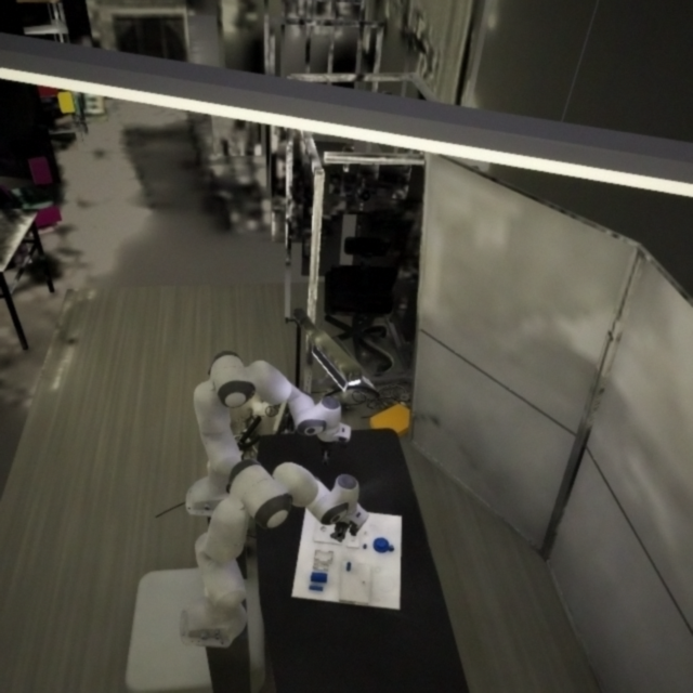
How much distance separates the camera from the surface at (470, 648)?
2.86m
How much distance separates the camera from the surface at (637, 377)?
2.10m
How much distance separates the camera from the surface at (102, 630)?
2.80m
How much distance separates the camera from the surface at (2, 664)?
2.66m
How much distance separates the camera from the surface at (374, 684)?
2.00m
